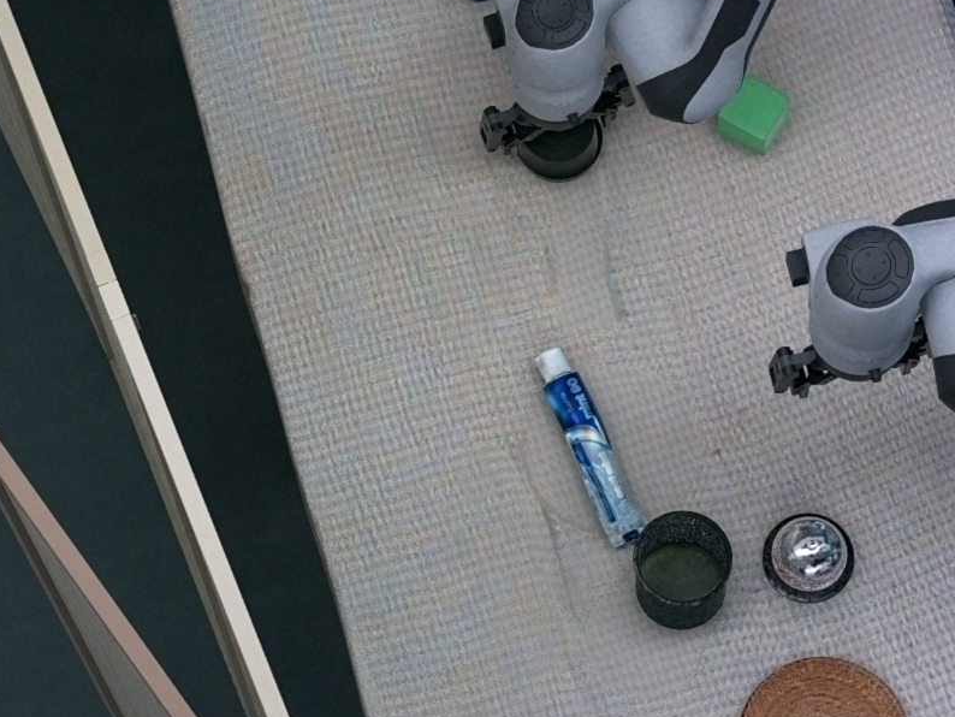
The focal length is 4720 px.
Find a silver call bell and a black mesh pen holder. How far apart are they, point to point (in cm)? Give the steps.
Silver call bell: pixel (813, 564), depth ≈ 434.8 cm
Black mesh pen holder: pixel (681, 597), depth ≈ 438.8 cm
Difference in the image plane ≈ 12.3 cm
Depth difference = 438.8 - 434.8 = 4.0 cm
Distance = sqrt(difference in the image plane^2 + depth difference^2) = sqrt(12.3^2 + 4.0^2) = 12.9 cm
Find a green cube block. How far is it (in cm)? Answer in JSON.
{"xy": [741, 124], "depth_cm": 446.2}
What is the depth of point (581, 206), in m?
4.500
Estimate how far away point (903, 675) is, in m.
4.359
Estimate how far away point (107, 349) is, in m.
5.139
